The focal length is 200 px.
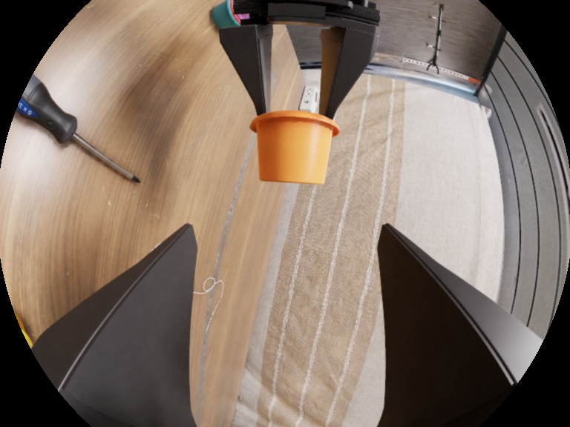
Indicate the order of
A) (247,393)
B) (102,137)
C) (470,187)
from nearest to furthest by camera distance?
(102,137) < (470,187) < (247,393)

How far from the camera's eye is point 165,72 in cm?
18.2

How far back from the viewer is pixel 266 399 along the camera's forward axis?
19.61 inches

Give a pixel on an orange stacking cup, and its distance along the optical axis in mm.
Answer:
(305, 140), 107 mm

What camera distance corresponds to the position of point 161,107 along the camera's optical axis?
197 mm

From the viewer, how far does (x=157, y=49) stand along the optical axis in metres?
0.15

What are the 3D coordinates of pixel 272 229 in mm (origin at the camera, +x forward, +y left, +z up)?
(615, 38, -50)

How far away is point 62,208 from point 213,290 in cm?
31.6

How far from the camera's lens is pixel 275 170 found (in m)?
0.11

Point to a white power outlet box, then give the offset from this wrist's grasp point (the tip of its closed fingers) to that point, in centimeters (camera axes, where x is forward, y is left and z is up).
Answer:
(308, 96), offset (58.5, -8.7, 45.1)

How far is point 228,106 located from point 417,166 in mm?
591

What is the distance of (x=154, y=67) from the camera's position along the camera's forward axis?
16.3 centimetres

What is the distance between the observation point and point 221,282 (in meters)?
0.39

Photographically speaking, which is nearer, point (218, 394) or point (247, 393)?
point (218, 394)

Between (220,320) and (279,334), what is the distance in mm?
246

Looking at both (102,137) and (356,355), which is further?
(356,355)

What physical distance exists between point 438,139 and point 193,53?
77.2 centimetres

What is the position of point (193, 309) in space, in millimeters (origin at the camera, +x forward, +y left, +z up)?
(311, 170, -178)

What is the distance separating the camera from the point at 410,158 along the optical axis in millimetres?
561
